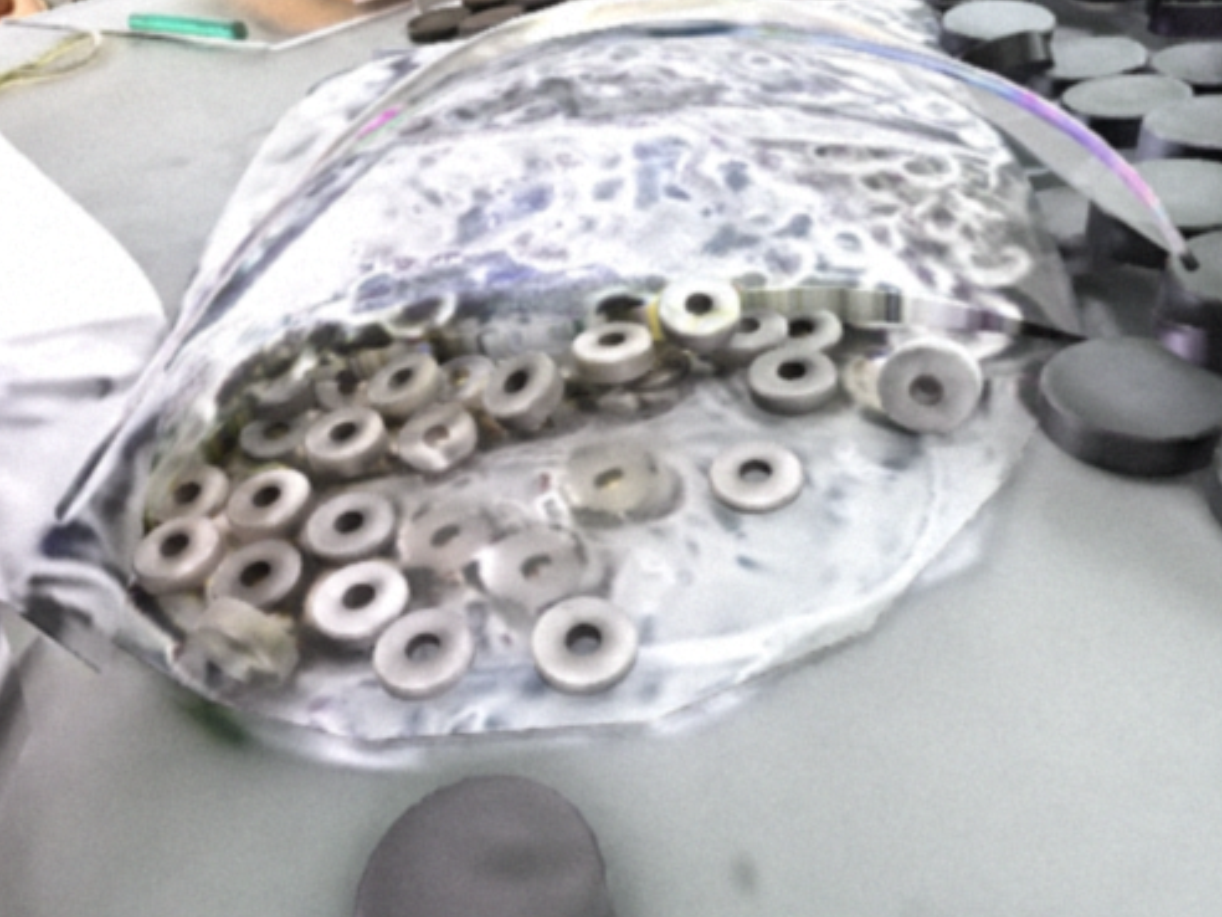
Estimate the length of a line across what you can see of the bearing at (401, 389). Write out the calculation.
Actual size ~ 1.8 cm
Endpoints: (373, 407), (439, 367)
Size in the image = sqrt((439 - 373)**2 + (407 - 367)**2) = 77 px
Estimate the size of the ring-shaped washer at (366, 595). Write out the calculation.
Actual size ~ 1.9 cm
Endpoints: (323, 639), (394, 568)
Size in the image = sqrt((394 - 323)**2 + (639 - 568)**2) = 100 px
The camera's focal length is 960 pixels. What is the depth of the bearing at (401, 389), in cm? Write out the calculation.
Depth = focal length * actual size / size in the image = 960 * 1.8 / 77 = 22.4 cm
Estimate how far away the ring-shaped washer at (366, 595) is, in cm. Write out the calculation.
Depth = focal length * actual size / size in the image = 960 * 1.9 / 100 = 18.2 cm
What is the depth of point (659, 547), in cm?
18.6
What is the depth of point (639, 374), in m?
0.22
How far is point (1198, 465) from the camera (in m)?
0.18
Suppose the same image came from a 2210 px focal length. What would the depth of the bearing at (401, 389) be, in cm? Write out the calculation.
Depth = focal length * actual size / size in the image = 2210 * 1.8 / 77 = 51.7 cm
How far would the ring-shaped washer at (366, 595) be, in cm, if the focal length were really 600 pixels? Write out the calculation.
Depth = focal length * actual size / size in the image = 600 * 1.9 / 100 = 11.4 cm
